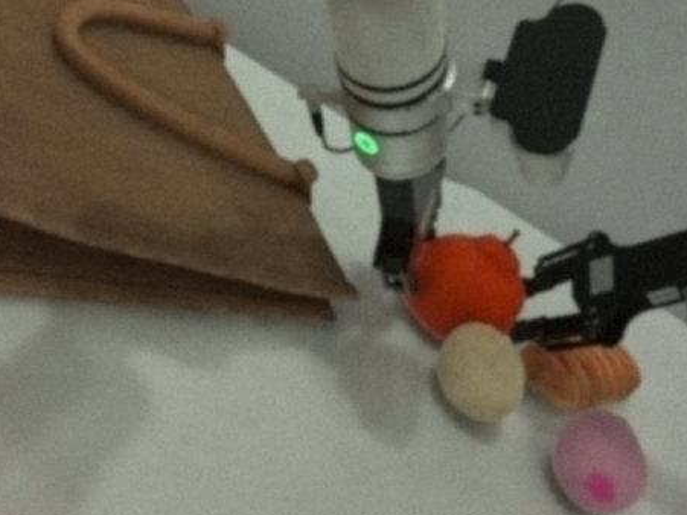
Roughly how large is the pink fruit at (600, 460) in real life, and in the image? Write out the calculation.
Real size ~ 6.6 cm
Edges: (600, 410), (600, 513)
Size in pixels = 513 - 410 = 103 px
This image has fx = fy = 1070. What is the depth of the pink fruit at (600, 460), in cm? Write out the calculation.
Depth = focal length * real size / size in pixels = 1070 * 6.6 / 103 = 68.6 cm
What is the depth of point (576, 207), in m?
1.045
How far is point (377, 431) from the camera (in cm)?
62.6
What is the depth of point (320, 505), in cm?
54.7
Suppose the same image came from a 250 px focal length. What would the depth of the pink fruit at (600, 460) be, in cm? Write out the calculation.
Depth = focal length * real size / size in pixels = 250 * 6.6 / 103 = 16.0 cm
